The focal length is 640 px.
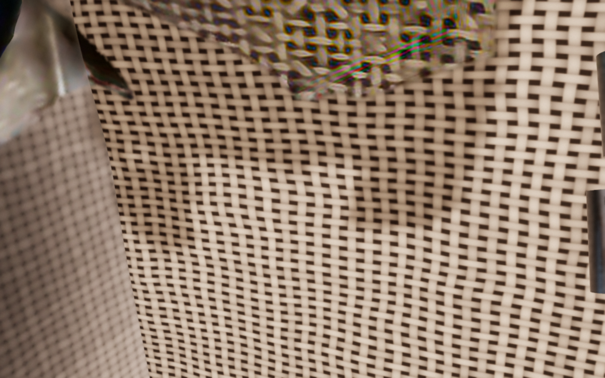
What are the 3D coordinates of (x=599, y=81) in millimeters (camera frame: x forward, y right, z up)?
(177, 83, 30)

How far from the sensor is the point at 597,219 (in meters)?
0.176

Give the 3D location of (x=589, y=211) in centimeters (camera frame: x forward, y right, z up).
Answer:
(18.0, 8.1, -0.6)

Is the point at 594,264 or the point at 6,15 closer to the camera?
the point at 594,264

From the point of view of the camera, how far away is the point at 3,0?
369 mm

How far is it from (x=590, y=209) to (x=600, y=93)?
3.3 centimetres

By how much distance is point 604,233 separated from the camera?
0.174 meters

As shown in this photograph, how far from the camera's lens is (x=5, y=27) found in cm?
37.5

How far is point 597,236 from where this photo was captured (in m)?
0.176

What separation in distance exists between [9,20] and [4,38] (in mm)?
11

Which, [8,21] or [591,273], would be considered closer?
[591,273]

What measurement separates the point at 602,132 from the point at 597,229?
0.089 feet

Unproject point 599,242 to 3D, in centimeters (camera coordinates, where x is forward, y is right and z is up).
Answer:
(17.5, 8.2, -1.5)

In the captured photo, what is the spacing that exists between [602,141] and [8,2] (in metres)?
0.336

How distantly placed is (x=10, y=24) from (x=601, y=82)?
1.094 ft

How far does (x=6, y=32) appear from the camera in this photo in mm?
376

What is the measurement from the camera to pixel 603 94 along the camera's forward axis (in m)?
0.175

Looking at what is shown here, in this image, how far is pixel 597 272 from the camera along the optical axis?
0.176 m

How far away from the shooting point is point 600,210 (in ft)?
0.576

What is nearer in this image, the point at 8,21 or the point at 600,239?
the point at 600,239
